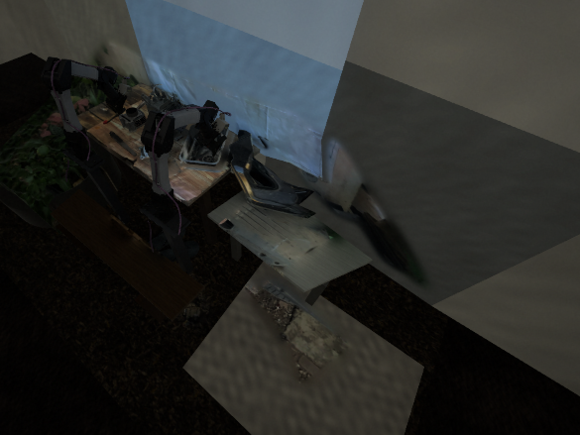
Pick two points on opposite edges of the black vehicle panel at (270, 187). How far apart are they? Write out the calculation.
Physical size ≈ 51.4 cm
Opposite edges: (230, 150), (303, 217)
Size in pixels = √((303 − 230)² + (217 − 150)²) = 99 px
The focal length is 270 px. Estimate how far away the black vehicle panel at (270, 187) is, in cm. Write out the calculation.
Depth = focal length × physical size ÷ size in pixels = 270 × 51.4 ÷ 99 = 140.2 cm
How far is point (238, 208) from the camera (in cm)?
143.0
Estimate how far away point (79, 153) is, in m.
1.36
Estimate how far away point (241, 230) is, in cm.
135.6
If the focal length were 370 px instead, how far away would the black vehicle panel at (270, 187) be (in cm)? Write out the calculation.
Depth = focal length × physical size ÷ size in pixels = 370 × 51.4 ÷ 99 = 192.1 cm
